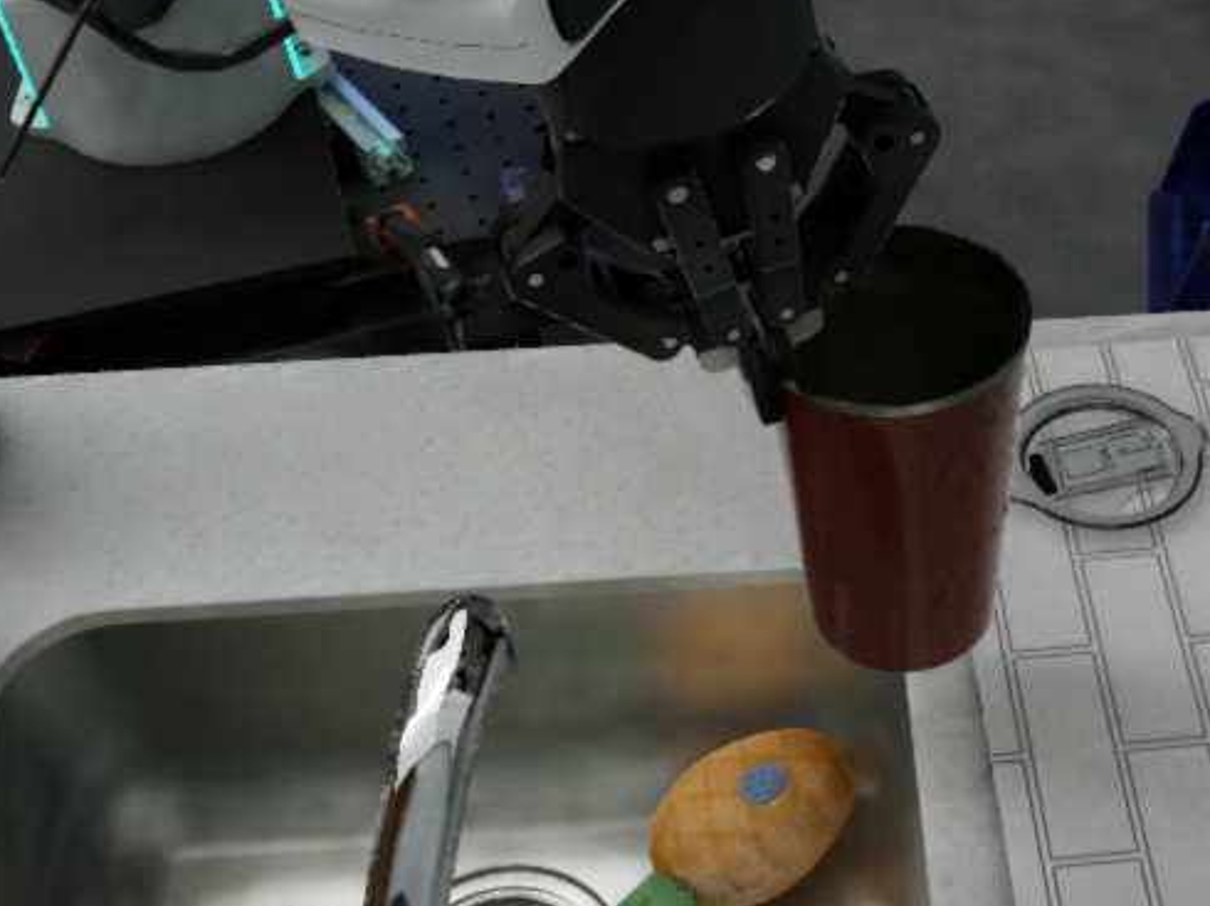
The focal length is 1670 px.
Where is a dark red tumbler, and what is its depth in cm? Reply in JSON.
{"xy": [932, 482], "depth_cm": 52.6}
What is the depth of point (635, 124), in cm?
40.6
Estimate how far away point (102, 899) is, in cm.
78.9
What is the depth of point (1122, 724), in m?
0.665
